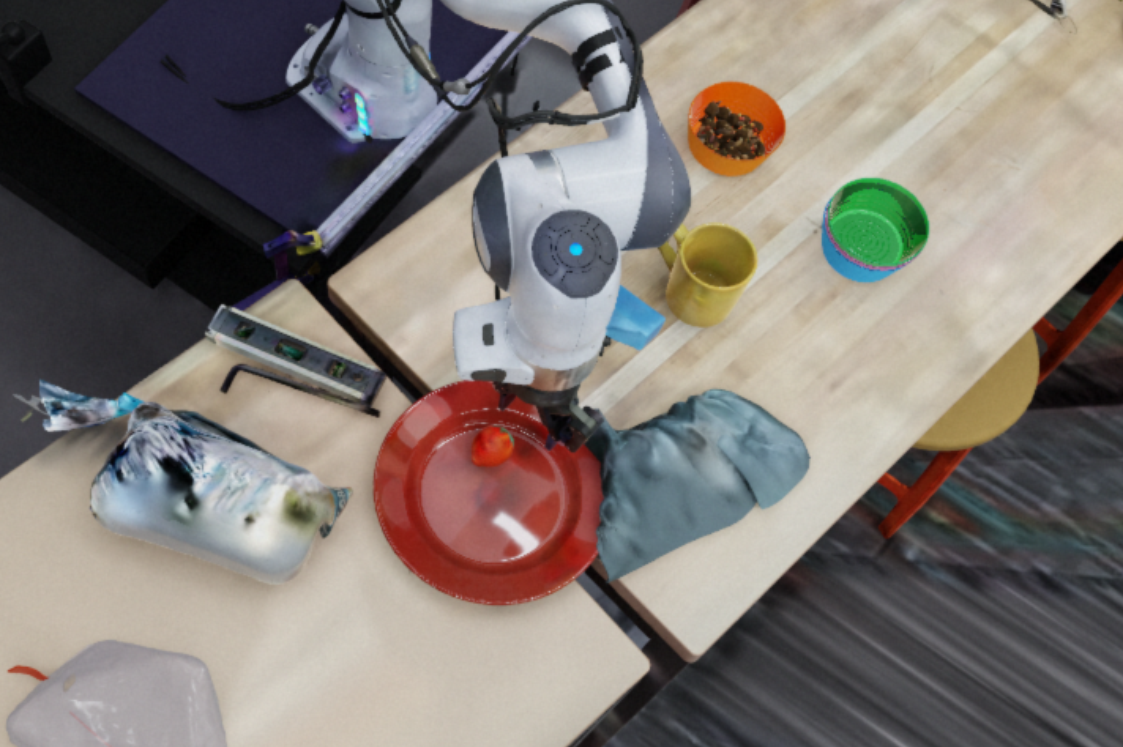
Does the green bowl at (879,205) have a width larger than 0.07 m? Yes.
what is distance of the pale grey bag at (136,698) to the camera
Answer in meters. 1.17 m.
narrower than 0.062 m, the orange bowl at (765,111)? No.
